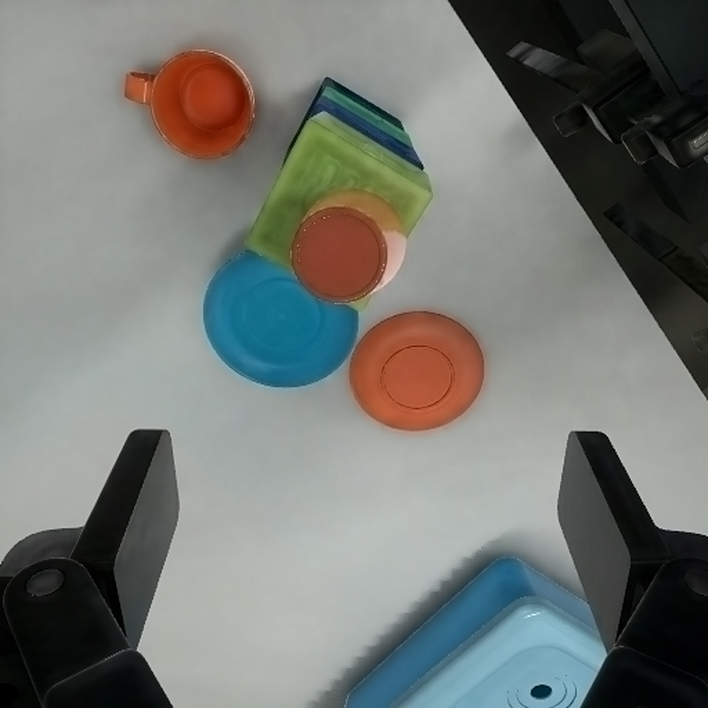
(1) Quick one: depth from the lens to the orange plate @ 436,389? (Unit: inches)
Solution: 21.7 inches
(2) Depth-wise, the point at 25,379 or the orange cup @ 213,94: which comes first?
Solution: The orange cup @ 213,94
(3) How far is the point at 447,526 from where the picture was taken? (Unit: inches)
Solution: 24.3 inches
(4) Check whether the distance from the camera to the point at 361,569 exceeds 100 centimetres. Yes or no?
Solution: No
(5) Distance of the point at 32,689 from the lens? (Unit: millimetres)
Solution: 107 millimetres
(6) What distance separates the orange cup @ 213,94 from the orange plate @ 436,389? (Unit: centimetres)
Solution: 24.9 centimetres
